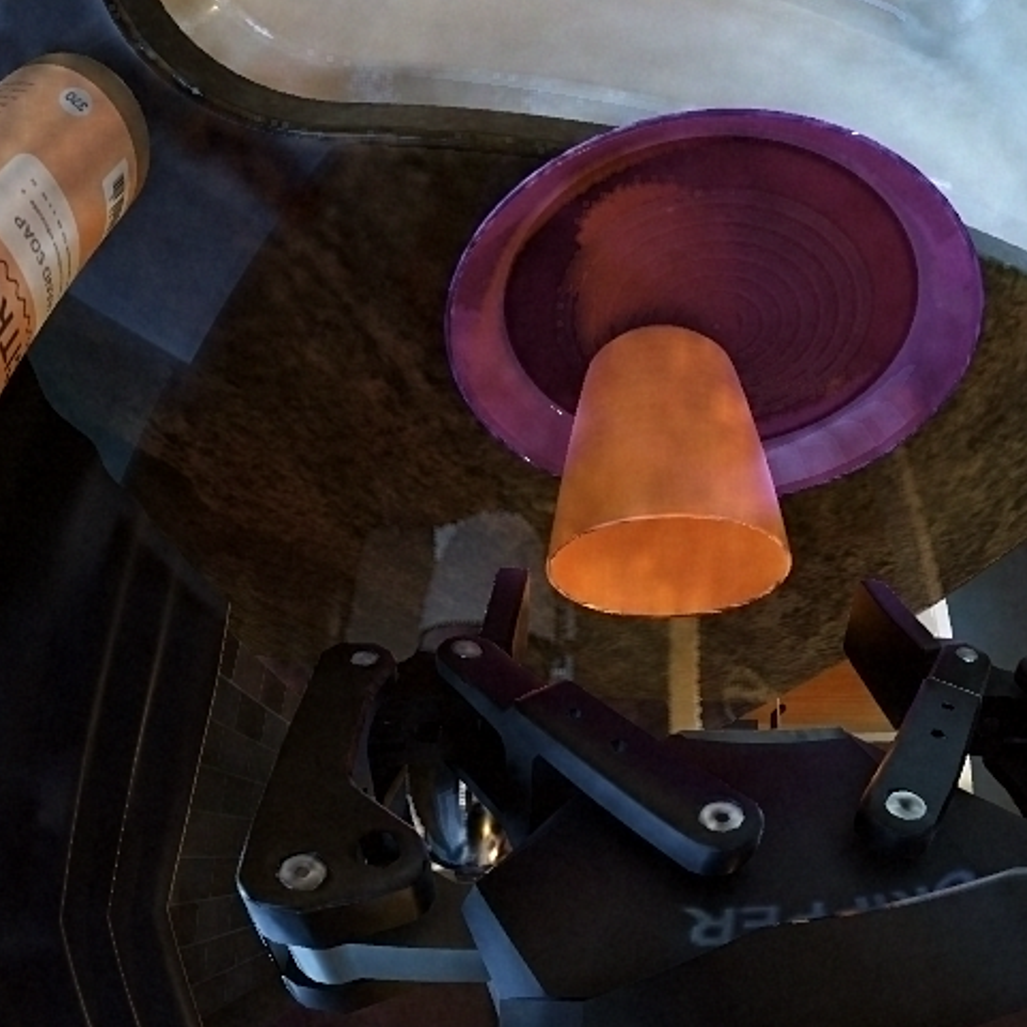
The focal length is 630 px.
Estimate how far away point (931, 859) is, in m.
0.065
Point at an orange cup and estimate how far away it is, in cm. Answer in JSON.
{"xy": [677, 402], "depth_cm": 18.7}
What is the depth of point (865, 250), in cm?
18.3
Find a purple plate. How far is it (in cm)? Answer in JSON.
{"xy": [801, 231], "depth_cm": 17.9}
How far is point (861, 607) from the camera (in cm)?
15.1
